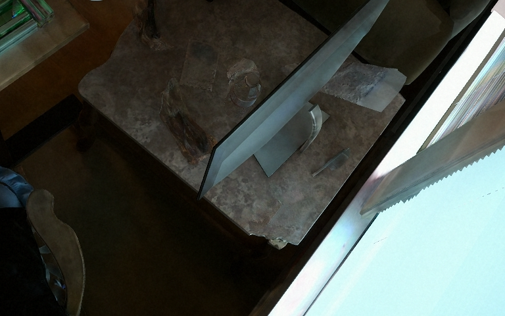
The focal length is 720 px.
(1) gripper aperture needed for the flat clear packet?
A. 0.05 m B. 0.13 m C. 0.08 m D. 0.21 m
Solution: C.
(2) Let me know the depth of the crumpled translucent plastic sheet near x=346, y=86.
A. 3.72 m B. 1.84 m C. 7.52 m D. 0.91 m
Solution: B.
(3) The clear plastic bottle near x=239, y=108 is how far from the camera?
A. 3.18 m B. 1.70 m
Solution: B.
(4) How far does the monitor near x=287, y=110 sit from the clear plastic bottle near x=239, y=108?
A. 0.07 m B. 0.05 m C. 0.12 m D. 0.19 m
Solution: D.
